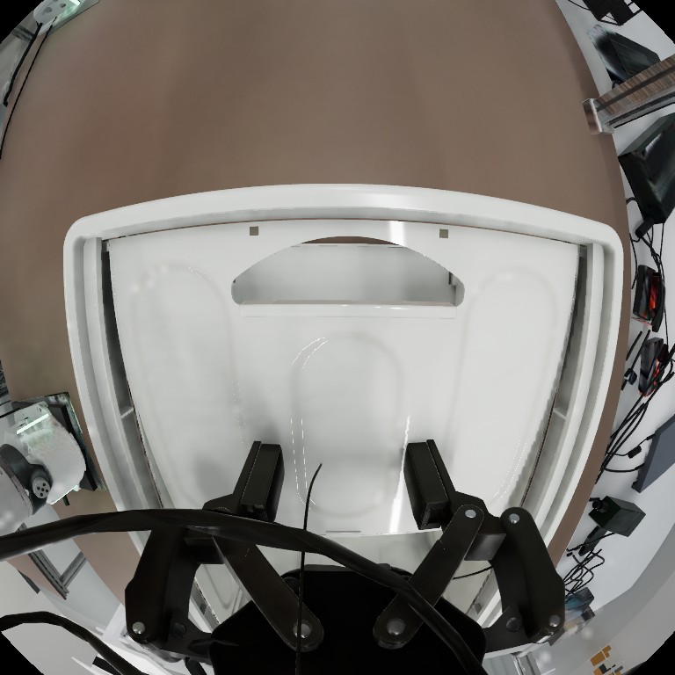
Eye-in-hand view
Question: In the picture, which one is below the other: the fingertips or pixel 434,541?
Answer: In the picture, pixel 434,541 is below the fingertips.

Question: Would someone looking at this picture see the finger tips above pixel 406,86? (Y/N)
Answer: N.

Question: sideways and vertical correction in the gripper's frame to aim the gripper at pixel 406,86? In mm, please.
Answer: Go 83 mm right and 324 mm up.

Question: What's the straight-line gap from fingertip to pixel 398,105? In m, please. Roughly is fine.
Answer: About 0.37 m.

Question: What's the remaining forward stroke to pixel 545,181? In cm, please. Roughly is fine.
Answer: Estimated 22 cm.

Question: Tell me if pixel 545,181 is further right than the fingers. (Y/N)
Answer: Y.

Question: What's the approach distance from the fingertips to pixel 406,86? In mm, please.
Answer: 228 mm.

